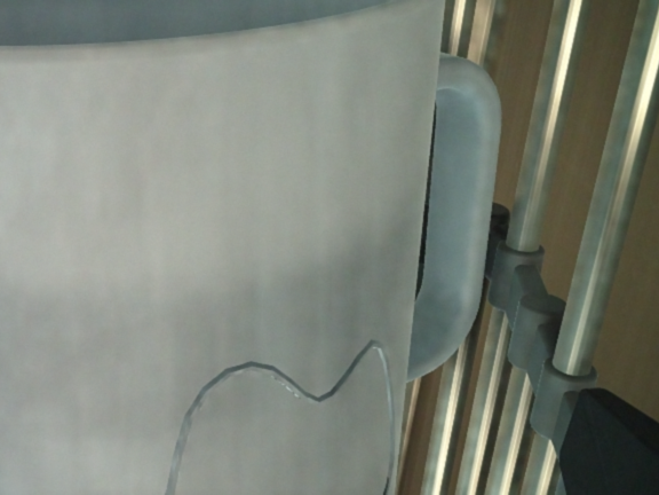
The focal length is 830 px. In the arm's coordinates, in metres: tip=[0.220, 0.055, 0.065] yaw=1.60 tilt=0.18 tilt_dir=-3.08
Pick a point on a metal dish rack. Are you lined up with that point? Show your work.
Metal dish rack: at (546, 387)
Where the gripper would land: (210, 238)
Offset right in the picture ≈ 0.059 m
Offset up in the picture ≈ -0.013 m
Picture right, in the arm's axes = (cos(yaw), sin(yaw)) = (cos(1.60), sin(1.60)) = (-0.029, 1.000)
Picture up, in the arm's axes = (-sin(yaw), cos(yaw)) = (-1.000, -0.029)
Move = offset right × picture right + offset up × picture up = 0.059 × (-0.029, 1.000) + (-0.013) × (-1.000, -0.029) = (0.011, 0.059) m
Goal = tip + move = (0.220, 0.055) + (0.011, 0.059) = (0.231, 0.114) m
Length of the move = √(0.011² + 0.059²) = 0.060 m
Lined up (within 0.02 m)? 0.060 ≥ 0.02, so no
